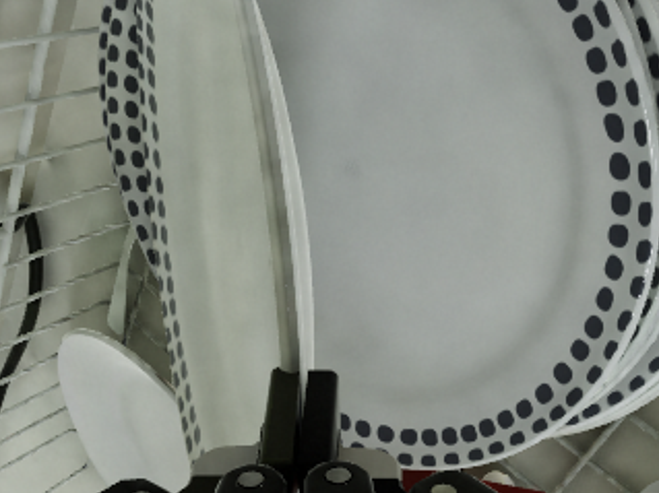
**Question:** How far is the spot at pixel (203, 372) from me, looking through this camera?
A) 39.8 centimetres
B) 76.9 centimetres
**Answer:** A)

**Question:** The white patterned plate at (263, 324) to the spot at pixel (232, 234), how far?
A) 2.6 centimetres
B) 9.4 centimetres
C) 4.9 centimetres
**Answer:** C)

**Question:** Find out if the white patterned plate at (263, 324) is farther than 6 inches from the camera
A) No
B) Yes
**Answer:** B)

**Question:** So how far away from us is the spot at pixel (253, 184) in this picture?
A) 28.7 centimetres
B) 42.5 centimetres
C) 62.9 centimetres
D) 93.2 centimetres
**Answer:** A)

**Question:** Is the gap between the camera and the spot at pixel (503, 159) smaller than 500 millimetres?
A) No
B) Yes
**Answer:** B)

